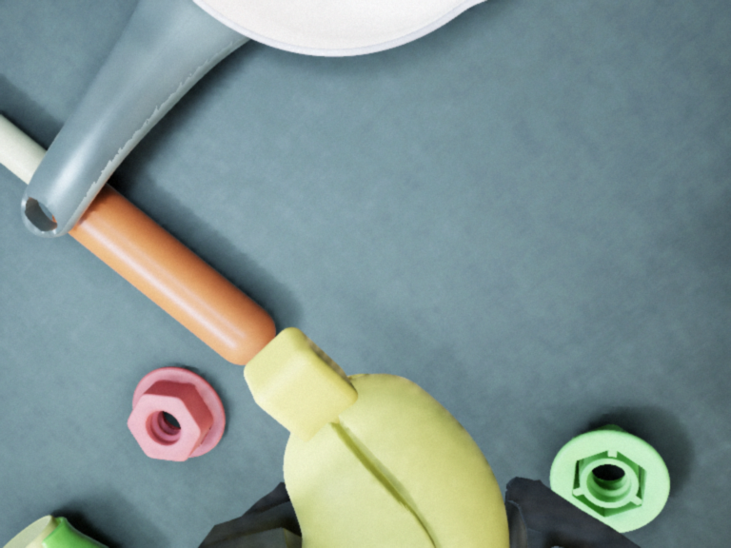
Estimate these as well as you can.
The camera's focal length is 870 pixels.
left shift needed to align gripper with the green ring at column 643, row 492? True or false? false
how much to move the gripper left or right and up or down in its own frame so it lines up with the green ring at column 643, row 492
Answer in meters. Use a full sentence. To line the gripper up with the green ring at column 643, row 492 in its own frame, it should move 0.076 m right and 0.057 m down.
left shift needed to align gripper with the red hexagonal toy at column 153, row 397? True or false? true
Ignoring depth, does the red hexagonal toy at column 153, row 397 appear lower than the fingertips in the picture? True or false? False.
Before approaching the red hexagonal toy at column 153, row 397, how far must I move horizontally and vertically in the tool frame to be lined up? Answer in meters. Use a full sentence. The alignment correction needed for the red hexagonal toy at column 153, row 397 in the gripper frame is 0.077 m left and 0.043 m down.
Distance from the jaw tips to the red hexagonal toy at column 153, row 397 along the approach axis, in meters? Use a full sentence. Moving straight along its axis, the tool tip reaches the level of the red hexagonal toy at column 153, row 397 after 0.140 m.
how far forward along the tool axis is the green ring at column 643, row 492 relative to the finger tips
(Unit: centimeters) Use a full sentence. The fingertips would draw level with the green ring at column 643, row 492 after a forward move of 10.3 cm.
